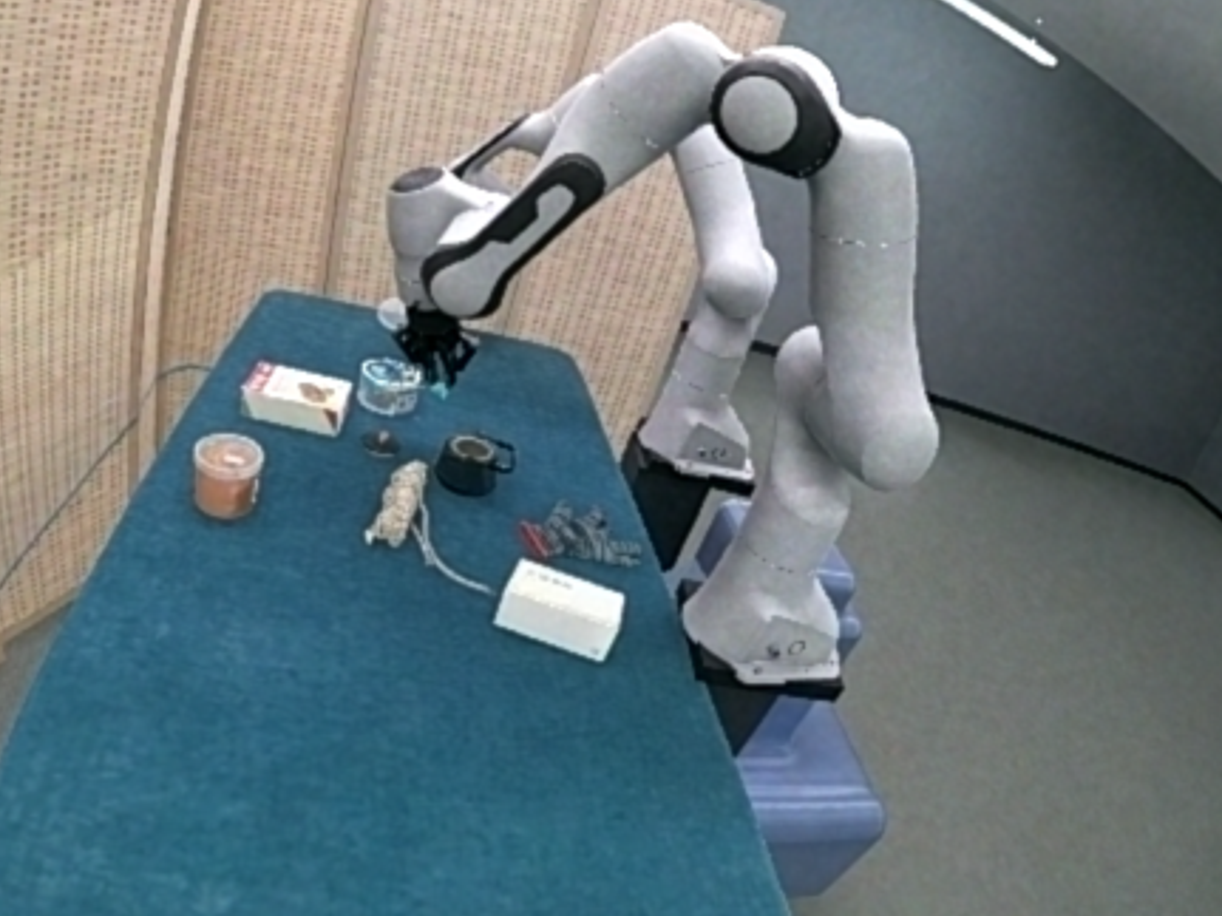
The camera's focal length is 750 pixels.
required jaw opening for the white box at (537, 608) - 8.0 centimetres.
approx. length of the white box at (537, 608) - 13.3 centimetres.
